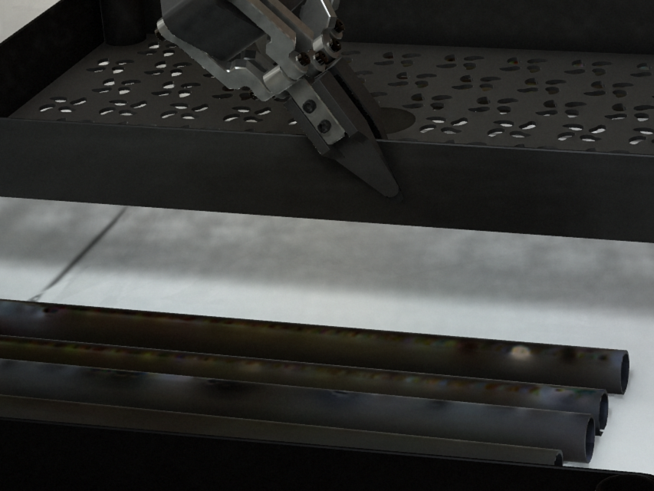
[INFO] farthest of pixel (139, 453) and pixel (560, 75): Pixel (560, 75).
[INFO] pixel (412, 83) to pixel (139, 453) dist: 30.6 cm.
[INFO] pixel (412, 83) farther than pixel (286, 461) by: 25.9 cm.
[INFO] farther object (pixel (524, 55) | pixel (321, 342)): Pixel (524, 55).
[INFO] pixel (153, 42) depth (from camera): 111.8 cm.
